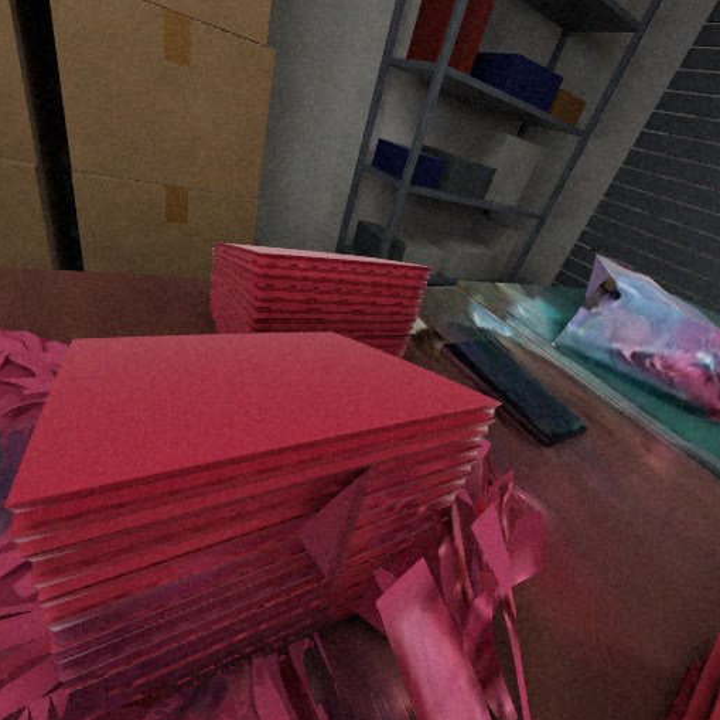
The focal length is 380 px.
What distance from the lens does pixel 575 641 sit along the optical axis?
207 millimetres

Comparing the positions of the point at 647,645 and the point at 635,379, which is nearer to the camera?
the point at 647,645

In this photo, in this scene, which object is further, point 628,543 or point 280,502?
point 628,543

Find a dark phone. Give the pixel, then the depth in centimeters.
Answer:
(524,399), 38.2 centimeters

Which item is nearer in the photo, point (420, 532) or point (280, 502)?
point (280, 502)

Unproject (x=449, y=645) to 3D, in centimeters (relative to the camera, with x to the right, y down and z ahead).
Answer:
(2.1, 6.7, 8.8)

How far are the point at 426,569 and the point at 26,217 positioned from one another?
4.386 feet

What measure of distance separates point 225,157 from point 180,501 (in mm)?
1285

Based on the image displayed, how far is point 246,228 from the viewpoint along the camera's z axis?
128.2 cm

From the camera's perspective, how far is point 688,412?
0.452 meters

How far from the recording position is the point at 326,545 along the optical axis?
4.76 inches

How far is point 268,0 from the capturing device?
0.980 metres

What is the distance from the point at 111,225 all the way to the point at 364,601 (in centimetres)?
126.2

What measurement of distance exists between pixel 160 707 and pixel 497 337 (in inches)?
19.33

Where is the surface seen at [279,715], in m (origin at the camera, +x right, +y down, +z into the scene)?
(-0.030, 0.133, 0.141)

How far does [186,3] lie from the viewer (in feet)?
3.015

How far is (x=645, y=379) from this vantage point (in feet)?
1.557

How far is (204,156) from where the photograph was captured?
3.645 feet
